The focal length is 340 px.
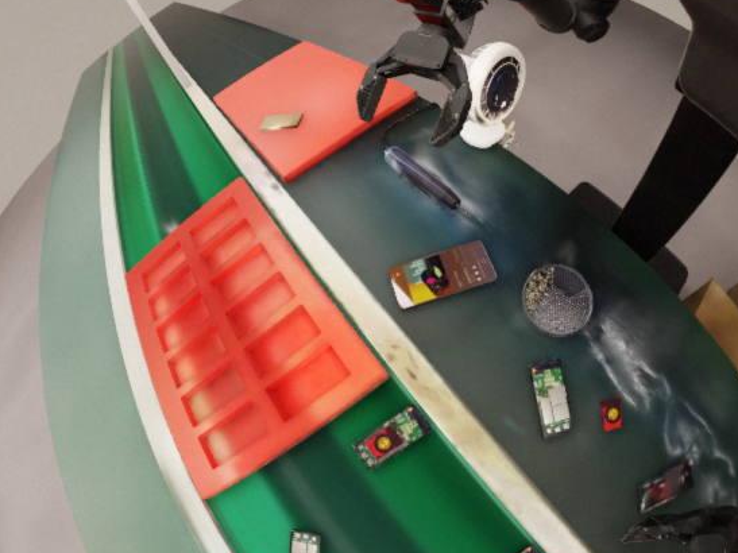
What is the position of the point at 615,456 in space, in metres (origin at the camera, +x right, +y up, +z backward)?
(0.365, -0.267, -0.365)

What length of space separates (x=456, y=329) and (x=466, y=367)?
60mm

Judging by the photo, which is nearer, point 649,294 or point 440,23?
point 440,23

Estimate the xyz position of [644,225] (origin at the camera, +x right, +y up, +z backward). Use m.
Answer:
(0.684, 0.115, -0.653)

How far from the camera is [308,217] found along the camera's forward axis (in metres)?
0.655

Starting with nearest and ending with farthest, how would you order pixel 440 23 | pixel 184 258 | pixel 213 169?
1. pixel 440 23
2. pixel 184 258
3. pixel 213 169

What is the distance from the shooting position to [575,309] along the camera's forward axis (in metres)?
0.466

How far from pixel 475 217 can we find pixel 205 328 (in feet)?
1.738

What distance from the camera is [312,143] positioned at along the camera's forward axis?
71.3cm

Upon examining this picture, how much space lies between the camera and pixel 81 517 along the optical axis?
45.9 centimetres

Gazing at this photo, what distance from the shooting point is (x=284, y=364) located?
0.524 m

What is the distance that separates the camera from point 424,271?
0.547 metres

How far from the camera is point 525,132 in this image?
5.187ft

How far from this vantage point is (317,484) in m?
0.455

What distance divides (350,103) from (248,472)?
2.619ft

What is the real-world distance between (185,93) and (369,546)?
1513 mm

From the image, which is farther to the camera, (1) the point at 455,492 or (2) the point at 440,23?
(1) the point at 455,492
